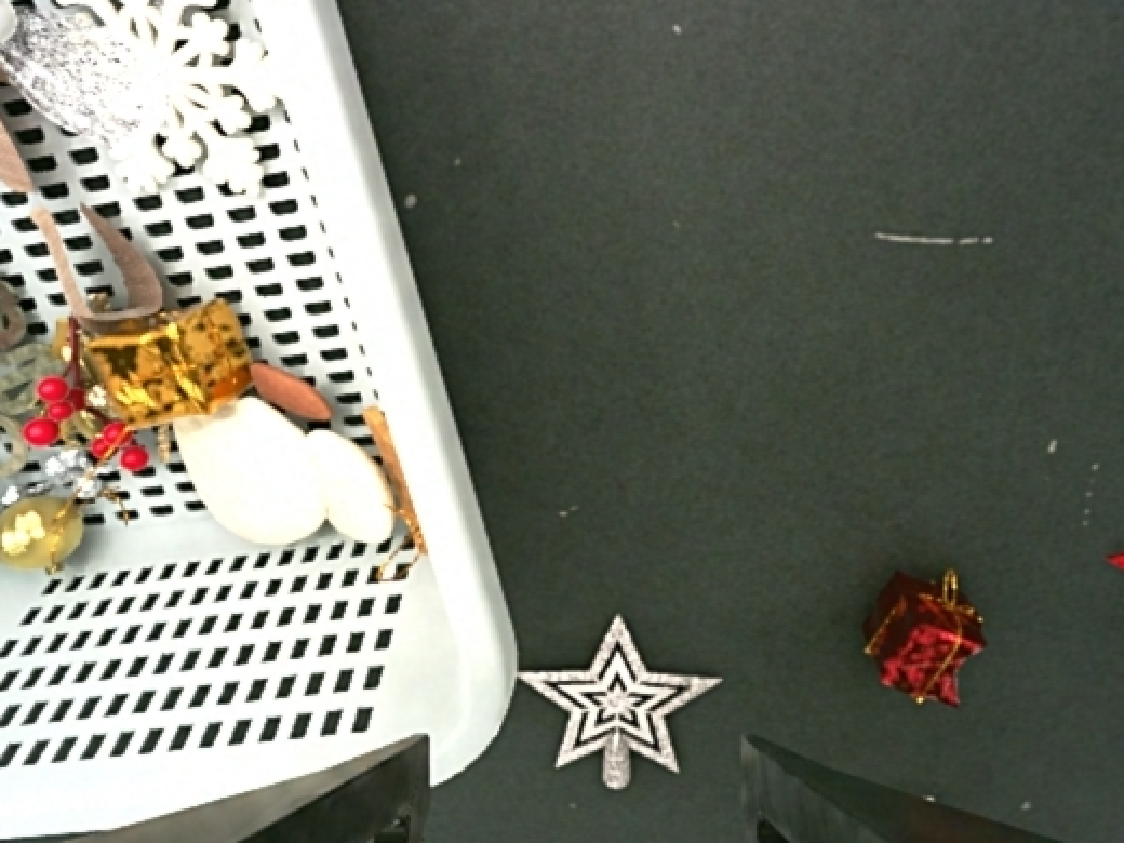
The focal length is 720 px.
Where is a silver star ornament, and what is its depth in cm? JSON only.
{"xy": [612, 748], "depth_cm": 33.9}
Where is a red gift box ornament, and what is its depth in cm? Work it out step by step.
Position in the image: (934, 638)
Opposite edges: (898, 689), (953, 575)
Size in pixels = √((953 - 898)² + (689 - 575)²) = 127 px
True size ≈ 5.1 cm
Depth = focal length · true size / size in pixels = 720 · 5.1 / 127 = 28.9 cm
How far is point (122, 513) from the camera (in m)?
0.312
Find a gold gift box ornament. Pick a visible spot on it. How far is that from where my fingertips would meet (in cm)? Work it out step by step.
Where the fingertips would meet: at (585, 768), depth ≈ 13.7 cm
Gold gift box ornament: at (154, 375), depth ≈ 24.2 cm
Forward = object depth - fingertip depth = 24.2 - 13.7 = 10.5 cm
Right of the fingertips ≈ -14.8 cm
Down from the fingertips ≈ -7.1 cm
Distance = √(forward² + right² + down²) = √(10.5² + (-14.8)² + (-7.1)²) = 19.5 cm
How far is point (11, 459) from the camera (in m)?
0.286
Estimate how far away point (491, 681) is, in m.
0.198
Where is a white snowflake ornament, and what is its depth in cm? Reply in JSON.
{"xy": [247, 78], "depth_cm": 22.9}
